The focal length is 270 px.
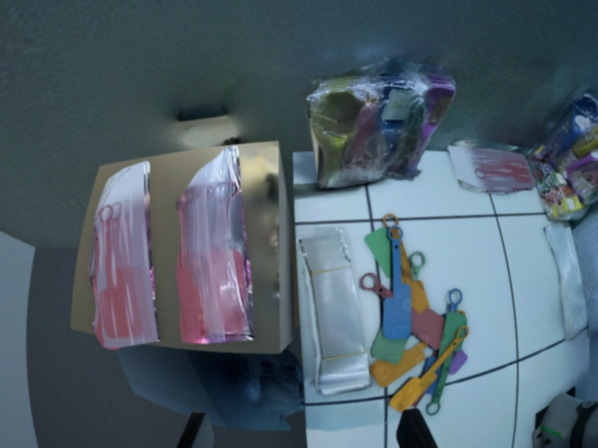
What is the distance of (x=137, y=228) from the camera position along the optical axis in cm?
35.1

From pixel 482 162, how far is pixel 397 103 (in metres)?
0.363

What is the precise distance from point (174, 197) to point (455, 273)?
1.768ft

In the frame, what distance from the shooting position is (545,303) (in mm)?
429

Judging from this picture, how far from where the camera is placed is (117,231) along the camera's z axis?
0.350 metres

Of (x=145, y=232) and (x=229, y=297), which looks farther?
(x=145, y=232)

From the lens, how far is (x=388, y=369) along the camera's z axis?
1.349ft

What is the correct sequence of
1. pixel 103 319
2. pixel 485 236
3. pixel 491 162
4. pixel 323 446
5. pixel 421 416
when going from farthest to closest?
pixel 491 162 → pixel 485 236 → pixel 323 446 → pixel 103 319 → pixel 421 416

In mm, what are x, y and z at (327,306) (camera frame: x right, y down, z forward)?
(49, 141, 443)

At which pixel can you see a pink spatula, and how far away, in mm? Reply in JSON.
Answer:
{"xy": [423, 322], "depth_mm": 429}

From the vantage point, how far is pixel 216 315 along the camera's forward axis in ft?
1.020

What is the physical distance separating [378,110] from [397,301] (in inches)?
12.77

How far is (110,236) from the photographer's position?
34.8cm

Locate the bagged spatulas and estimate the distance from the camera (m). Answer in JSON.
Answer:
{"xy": [204, 263], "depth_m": 0.336}

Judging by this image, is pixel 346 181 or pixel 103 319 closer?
pixel 103 319

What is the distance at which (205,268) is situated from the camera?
0.333 metres

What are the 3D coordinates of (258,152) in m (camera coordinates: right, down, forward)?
(-0.063, -0.112, 0.404)

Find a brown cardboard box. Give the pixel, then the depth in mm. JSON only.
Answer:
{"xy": [265, 161], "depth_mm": 397}

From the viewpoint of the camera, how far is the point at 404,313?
0.435 m

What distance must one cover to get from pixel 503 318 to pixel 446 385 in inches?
7.53
